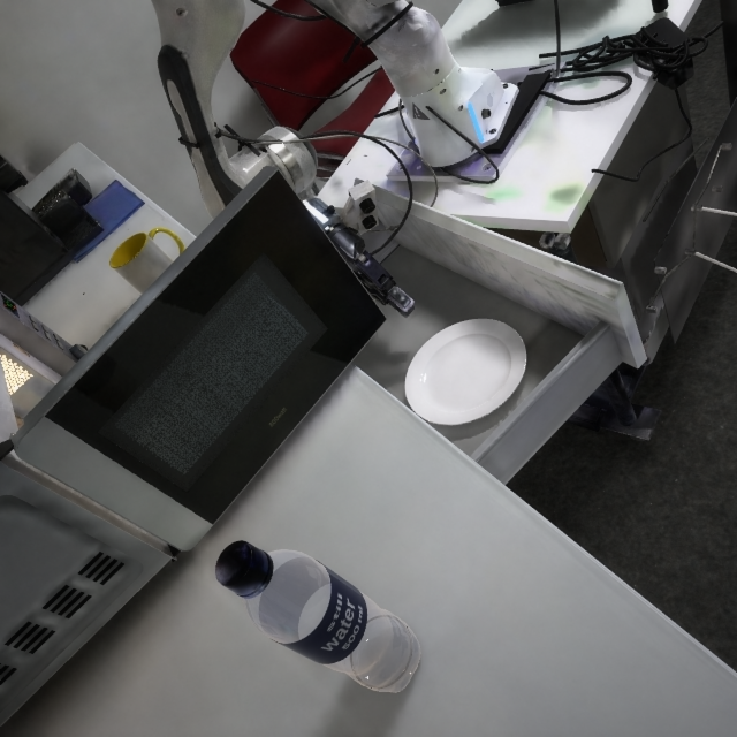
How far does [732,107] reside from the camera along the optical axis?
4.467 feet

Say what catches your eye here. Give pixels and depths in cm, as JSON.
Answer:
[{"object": "white plate", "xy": [472, 374], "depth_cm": 94.9}, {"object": "white mug", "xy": [147, 265], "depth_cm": 108.1}, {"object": "grey microwave", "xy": [185, 392], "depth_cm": 65.7}, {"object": "blue mat", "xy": [108, 215], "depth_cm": 149.4}, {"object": "plastic water bottle", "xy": [380, 641], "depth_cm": 48.7}]

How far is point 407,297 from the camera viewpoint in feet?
3.179

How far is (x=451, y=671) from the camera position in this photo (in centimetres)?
52.2

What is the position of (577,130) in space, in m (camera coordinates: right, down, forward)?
(0.355, -0.403, 1.097)

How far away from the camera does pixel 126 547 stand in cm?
68.3

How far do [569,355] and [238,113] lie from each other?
1.820m

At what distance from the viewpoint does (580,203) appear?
1005 mm

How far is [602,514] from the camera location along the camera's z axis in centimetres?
146.4

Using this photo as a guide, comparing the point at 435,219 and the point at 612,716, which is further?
the point at 435,219

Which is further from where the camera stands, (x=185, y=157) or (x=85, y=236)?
(x=185, y=157)

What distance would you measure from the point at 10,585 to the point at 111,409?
0.201m

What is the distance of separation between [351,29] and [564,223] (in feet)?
1.525

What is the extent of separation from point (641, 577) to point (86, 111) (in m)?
2.004

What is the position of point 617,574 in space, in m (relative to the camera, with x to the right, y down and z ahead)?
(0.530, 0.437, 1.374)

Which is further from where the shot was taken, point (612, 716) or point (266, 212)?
point (266, 212)

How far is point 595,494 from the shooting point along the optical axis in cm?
149.9

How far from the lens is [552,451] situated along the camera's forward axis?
161.7 cm
